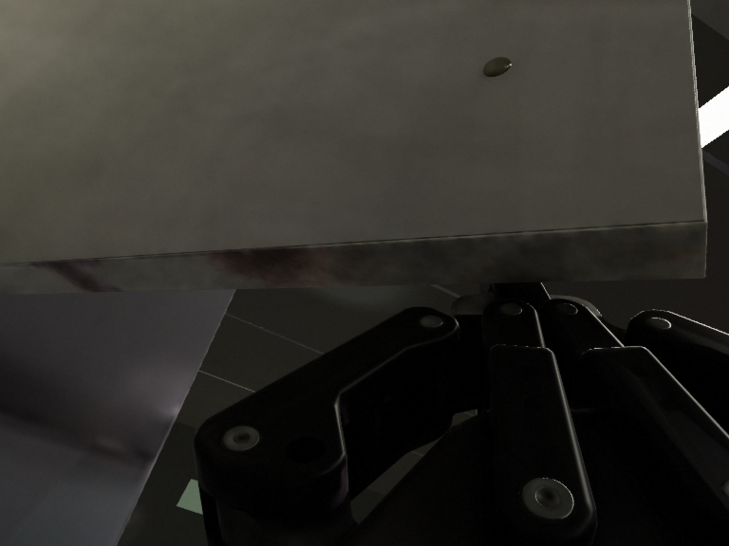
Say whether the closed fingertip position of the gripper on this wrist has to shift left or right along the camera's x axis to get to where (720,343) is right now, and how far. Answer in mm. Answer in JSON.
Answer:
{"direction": "right", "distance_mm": 32}

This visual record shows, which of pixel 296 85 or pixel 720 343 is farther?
pixel 296 85

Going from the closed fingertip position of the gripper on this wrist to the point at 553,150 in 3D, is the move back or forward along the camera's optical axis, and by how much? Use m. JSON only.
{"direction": "back", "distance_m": 0.036}

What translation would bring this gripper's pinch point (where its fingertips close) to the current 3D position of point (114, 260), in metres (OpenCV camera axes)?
(-0.119, -0.006, 0.018)

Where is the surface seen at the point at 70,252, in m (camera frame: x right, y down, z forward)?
(-0.099, -0.007, 0.199)

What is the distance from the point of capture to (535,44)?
161mm

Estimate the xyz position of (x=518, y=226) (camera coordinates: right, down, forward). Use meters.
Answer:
(0.034, -0.010, 0.123)

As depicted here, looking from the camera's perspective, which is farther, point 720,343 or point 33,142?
point 33,142

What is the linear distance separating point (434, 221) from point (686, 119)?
6.0 cm

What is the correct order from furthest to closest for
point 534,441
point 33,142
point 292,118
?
point 33,142 > point 292,118 > point 534,441

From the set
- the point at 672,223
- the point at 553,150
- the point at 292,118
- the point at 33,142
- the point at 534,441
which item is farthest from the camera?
the point at 33,142

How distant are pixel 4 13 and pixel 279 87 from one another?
0.427 meters

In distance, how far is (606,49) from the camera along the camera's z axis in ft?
0.480

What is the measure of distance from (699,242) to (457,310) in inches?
2.09

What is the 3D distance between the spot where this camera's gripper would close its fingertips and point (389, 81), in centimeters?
7.1

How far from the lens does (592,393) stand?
0.322ft

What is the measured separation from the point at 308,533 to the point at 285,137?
0.441 feet

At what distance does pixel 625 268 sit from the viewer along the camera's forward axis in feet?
0.398

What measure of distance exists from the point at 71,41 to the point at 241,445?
0.363 metres

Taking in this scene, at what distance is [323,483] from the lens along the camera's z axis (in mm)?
80

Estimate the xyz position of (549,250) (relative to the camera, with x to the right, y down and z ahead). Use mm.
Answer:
(41, -5, 124)

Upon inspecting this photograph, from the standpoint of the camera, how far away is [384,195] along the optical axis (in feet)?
0.486

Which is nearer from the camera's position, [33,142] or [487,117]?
[487,117]

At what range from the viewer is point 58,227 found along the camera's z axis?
0.214 m

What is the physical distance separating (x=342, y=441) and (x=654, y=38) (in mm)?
128

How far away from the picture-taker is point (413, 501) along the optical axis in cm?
7.8

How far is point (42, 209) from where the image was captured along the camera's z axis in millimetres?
229
